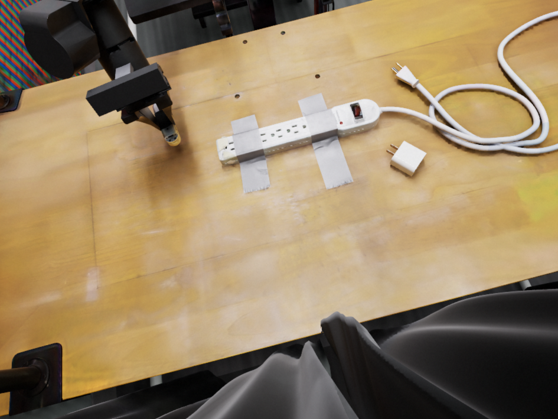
Can you tell how far the white power strip @ (x=282, y=137) is from the camera? Measure in centimetres.
59.2 cm
Between the white charging adapter @ (x=411, y=160) and the duct tape @ (x=245, y=127), which is at greater depth?
the duct tape
Could you check which is nearer to the camera, pixel (x=231, y=23) or pixel (x=404, y=200)?
pixel (x=404, y=200)
please estimate depth for pixel (x=557, y=73)
Measure in centimetres.
59.8 cm
Do you think pixel (x=132, y=196) or pixel (x=110, y=389) is closer to the camera?
pixel (x=132, y=196)
depth from camera for pixel (x=112, y=286)
Measure in centimetres.
57.3 cm
